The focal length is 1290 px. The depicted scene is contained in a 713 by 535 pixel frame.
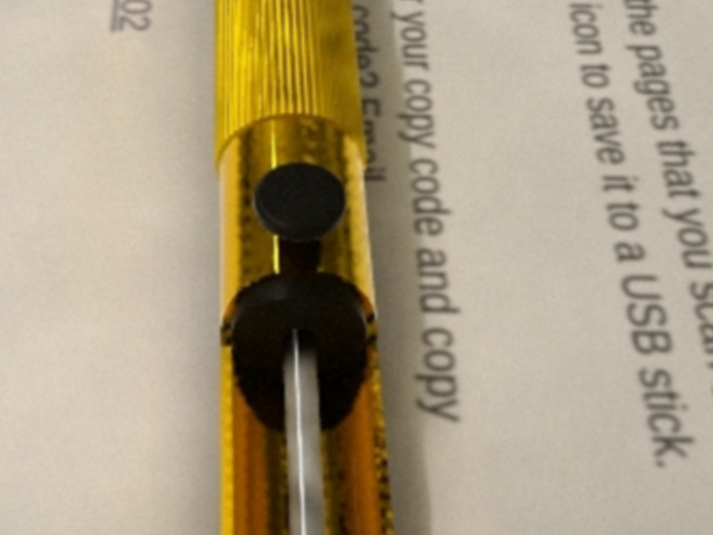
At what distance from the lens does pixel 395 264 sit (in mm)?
175

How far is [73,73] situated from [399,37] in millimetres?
51

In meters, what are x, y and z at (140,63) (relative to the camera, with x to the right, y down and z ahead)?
(-0.033, -0.031, 0.195)

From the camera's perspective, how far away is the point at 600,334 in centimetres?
17.0

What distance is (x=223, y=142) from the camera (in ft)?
0.546

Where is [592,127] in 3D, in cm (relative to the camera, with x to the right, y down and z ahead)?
(3.4, -2.0, 19.3)

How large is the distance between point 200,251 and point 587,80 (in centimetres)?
6.6

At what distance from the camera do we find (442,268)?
17.5 cm

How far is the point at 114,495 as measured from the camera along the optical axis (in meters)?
0.150

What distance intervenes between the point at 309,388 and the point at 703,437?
0.163ft

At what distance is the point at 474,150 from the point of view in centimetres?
18.9

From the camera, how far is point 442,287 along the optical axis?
17.3cm

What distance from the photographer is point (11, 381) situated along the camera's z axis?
6.25 inches

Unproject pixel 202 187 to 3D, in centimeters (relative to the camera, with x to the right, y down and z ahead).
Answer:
(-2.2, -1.1, 18.1)

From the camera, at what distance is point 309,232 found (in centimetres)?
14.5
